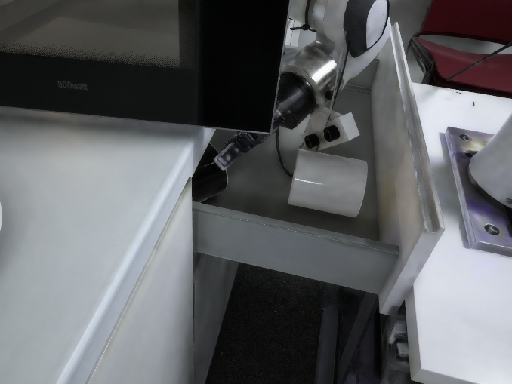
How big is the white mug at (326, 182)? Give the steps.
Actual span ≈ 9.5 cm
Opposite edges: (293, 176), (364, 190)
Span in the image = √((364 - 293)² + (190 - 176)²) = 72 px
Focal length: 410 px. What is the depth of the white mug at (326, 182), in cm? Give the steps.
Depth = focal length · actual span / span in the image = 410 · 9.5 / 72 = 54.1 cm
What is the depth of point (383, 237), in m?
0.55
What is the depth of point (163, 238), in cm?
36.4
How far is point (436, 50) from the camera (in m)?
1.62
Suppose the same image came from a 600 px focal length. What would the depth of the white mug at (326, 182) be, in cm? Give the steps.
Depth = focal length · actual span / span in the image = 600 · 9.5 / 72 = 79.2 cm
